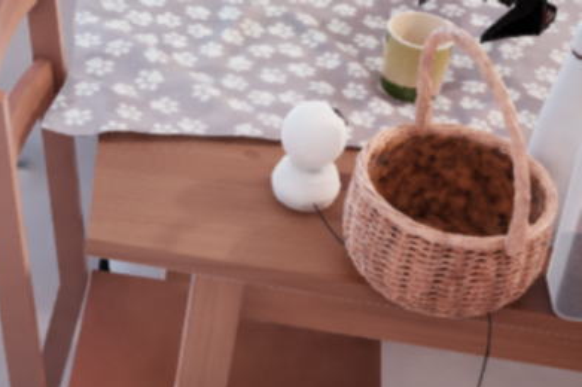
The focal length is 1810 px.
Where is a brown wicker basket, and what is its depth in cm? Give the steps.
Location: (480, 234)
Endpoints: (395, 302), (513, 106)
Apparent size = √((513 - 395)² + (302 - 106)²) = 229 px
True size ≈ 23.1 cm
Depth = focal length · true size / apparent size = 1810 · 23.1 / 229 = 182.6 cm
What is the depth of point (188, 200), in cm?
189.0
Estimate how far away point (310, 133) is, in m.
1.844
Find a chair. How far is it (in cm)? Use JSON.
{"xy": [128, 317], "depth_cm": 216.0}
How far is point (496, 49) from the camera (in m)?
2.199
